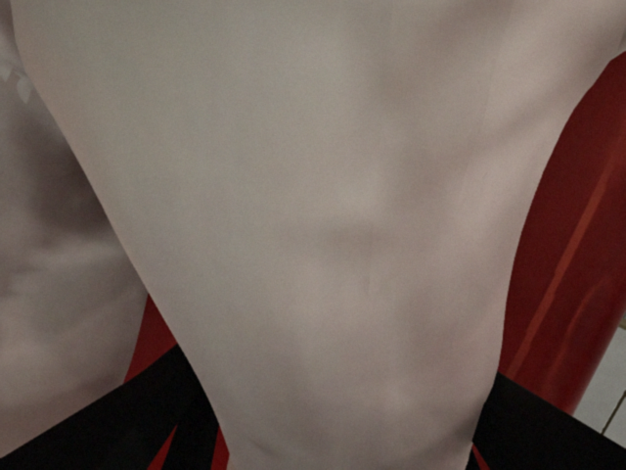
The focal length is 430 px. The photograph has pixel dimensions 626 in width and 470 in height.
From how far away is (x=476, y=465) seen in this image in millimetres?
90

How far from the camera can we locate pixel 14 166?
8.2cm

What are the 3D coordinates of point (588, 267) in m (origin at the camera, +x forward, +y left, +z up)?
(0.133, -0.085, -0.010)

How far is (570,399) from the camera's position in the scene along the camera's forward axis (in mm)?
136

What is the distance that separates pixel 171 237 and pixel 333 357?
2.2cm

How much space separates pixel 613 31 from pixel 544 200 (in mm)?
111

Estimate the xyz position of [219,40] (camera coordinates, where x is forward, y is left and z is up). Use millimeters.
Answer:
(32, 7, 15)

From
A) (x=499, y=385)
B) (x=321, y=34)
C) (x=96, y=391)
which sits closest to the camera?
(x=321, y=34)

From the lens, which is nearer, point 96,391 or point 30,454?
point 30,454

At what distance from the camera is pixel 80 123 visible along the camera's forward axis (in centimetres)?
4.4

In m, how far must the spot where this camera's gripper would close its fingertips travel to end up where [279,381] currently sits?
0.063

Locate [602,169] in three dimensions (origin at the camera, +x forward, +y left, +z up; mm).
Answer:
(134, -90, 20)

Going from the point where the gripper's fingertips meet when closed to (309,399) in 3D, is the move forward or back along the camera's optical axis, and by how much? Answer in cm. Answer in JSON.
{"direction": "back", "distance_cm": 6.1}

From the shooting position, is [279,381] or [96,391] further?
[96,391]

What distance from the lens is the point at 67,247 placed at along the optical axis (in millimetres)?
94

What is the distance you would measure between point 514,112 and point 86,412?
7.1 centimetres

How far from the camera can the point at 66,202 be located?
89 millimetres

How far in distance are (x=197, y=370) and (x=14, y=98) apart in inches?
2.32

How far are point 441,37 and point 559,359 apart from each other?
0.439 ft

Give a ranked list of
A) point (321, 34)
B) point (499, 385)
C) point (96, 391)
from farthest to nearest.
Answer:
1. point (96, 391)
2. point (499, 385)
3. point (321, 34)

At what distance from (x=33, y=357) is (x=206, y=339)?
71 millimetres

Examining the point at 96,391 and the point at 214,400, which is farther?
the point at 96,391

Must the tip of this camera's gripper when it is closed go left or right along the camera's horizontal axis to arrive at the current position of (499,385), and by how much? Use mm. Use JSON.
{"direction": "right", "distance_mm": 30}

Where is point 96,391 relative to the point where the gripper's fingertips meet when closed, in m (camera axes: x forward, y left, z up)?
(0.003, 0.060, -0.016)

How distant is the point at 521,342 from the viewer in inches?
5.61

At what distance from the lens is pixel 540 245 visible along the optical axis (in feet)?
0.468

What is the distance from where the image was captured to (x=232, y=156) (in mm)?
37
